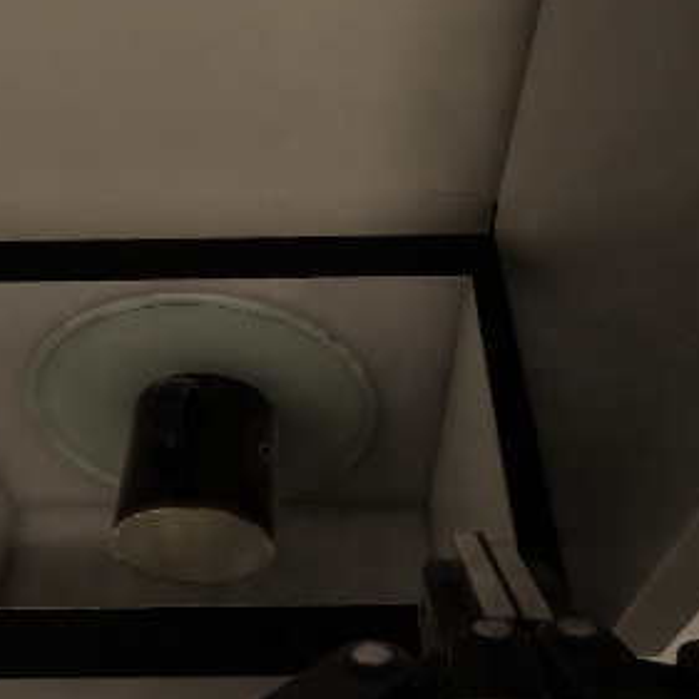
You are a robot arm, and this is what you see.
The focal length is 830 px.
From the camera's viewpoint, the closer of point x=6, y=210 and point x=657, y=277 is point x=657, y=277.
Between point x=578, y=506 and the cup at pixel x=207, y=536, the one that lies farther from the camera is the cup at pixel x=207, y=536.
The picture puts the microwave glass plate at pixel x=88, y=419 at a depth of 504 mm.
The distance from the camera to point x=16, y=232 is 463 mm.
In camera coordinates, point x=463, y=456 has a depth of 449 mm.
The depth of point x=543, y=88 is 354 mm.
